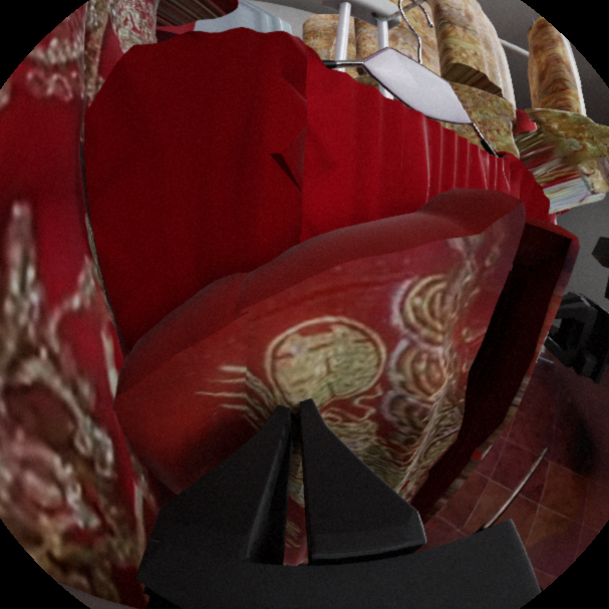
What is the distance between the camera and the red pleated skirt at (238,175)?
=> roughly 89 millimetres
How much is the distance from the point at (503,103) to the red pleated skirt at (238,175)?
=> roughly 493 millimetres
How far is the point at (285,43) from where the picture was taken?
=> roughly 67 millimetres
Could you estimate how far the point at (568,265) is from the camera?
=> roughly 108 millimetres
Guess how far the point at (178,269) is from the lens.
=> roughly 91 millimetres
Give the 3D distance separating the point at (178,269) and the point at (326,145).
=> roughly 82 millimetres
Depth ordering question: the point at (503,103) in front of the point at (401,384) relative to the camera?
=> no
